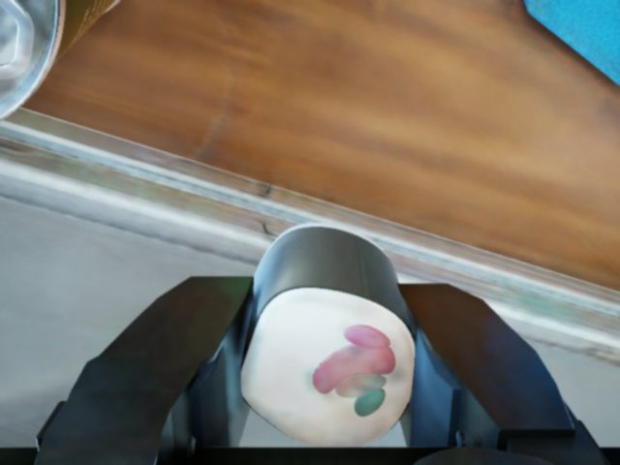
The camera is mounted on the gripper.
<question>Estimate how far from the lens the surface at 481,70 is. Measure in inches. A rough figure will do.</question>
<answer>Roughly 8 inches</answer>
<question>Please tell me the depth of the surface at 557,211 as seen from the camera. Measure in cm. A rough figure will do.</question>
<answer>Roughly 23 centimeters</answer>
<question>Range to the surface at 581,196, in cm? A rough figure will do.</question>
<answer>Roughly 23 centimeters</answer>
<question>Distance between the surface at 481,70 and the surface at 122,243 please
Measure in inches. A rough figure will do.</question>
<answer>Roughly 5 inches</answer>
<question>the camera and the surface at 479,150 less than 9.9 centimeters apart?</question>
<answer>No</answer>
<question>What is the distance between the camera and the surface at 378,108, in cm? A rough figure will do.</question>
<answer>Roughly 21 centimeters</answer>
